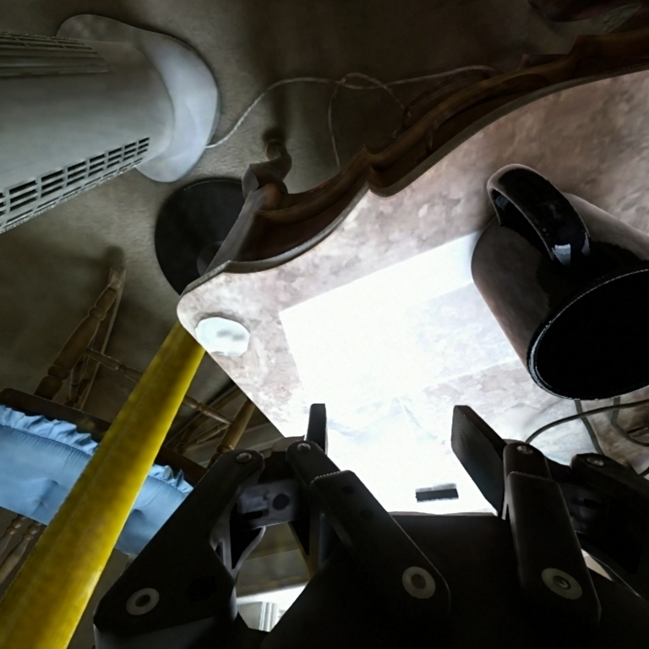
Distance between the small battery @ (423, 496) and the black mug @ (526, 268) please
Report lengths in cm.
Approximately 33.5 cm.

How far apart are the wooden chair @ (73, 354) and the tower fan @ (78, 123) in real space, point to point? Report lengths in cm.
Approximately 47.8 cm.

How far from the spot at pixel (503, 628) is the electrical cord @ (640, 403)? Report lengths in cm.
Approximately 31.9 cm.

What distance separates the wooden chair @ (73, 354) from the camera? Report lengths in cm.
Approximately 70.2 cm.

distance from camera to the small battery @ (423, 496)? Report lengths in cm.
Approximately 42.3 cm.

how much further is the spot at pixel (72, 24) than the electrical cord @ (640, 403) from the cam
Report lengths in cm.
Approximately 29.9 cm.

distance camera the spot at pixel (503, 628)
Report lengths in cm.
Approximately 6.2 cm.

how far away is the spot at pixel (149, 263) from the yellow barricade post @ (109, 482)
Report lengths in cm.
Approximately 63.0 cm.

